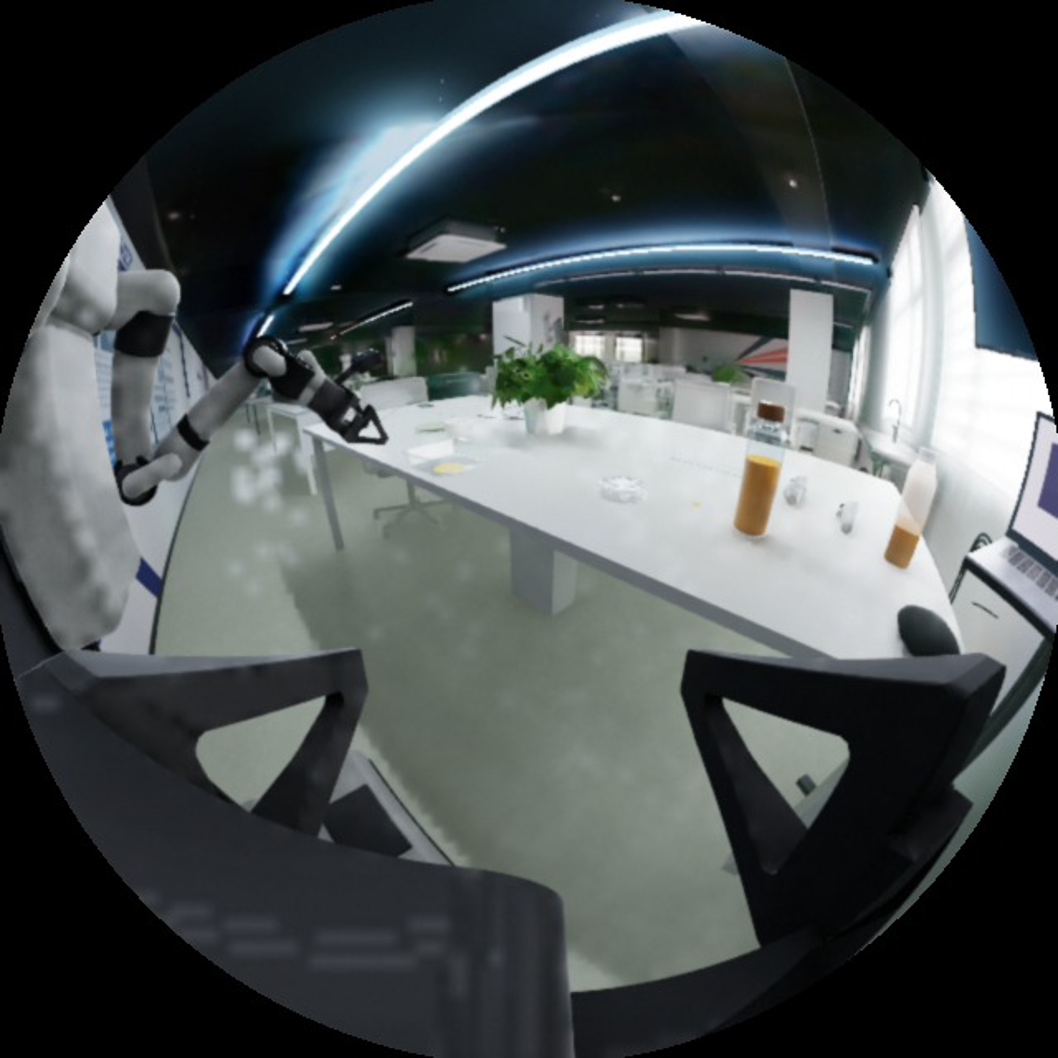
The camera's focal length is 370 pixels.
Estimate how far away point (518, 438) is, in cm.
117.1
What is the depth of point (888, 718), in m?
0.027
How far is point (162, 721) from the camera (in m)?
0.027
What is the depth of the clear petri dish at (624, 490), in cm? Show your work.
Real span ≈ 9.8 cm
Opposite edges: (597, 490), (647, 490)
Span in the image = 647 - 597 = 50 px
Depth = focal length * real span / span in the image = 370 * 9.8 / 50 = 72.5 cm
